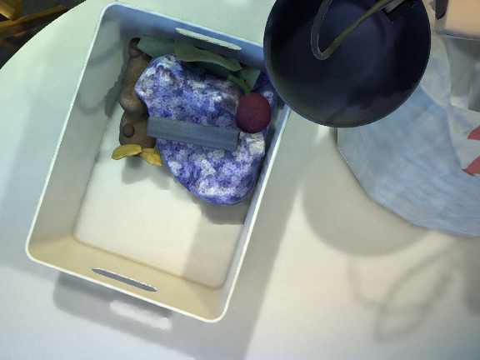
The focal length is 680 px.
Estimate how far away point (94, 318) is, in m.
1.102
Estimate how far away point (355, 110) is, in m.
0.759
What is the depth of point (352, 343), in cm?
103.8
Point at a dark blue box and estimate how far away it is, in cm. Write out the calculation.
Pixel: (227, 136)
Edges: (147, 125), (238, 141)
Apparent size = sqrt((238 - 147)^2 + (141 - 125)^2) = 92 px
Physical size ≈ 13.2 cm
Depth = focal length * physical size / apparent size = 680 * 13.2 / 92 = 97.6 cm
